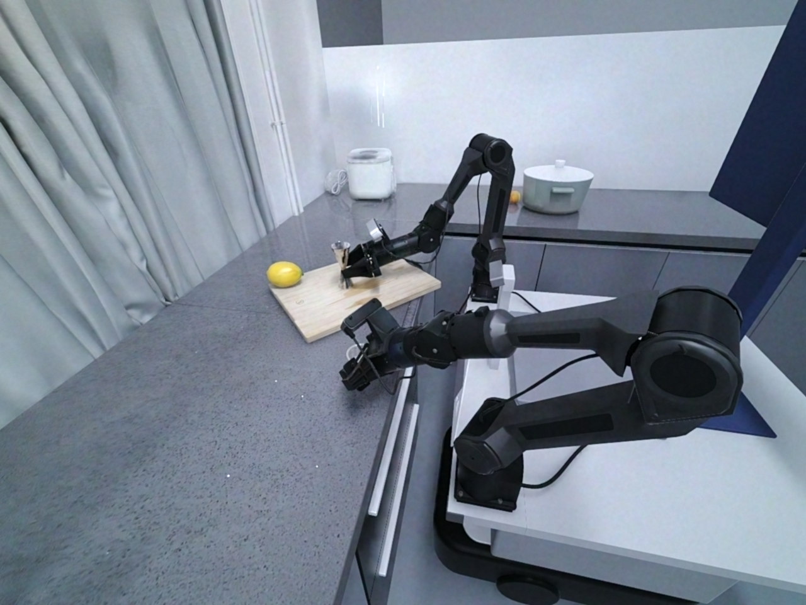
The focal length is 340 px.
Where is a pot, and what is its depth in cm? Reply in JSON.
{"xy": [534, 200], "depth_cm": 132.7}
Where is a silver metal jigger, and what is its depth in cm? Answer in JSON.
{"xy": [340, 253], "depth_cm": 80.8}
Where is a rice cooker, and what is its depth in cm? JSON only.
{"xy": [369, 180], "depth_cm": 148.6}
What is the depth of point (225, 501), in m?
0.45
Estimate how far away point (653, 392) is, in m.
0.26
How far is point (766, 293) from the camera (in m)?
0.55
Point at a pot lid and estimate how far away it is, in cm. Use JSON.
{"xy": [566, 175], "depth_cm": 125.8}
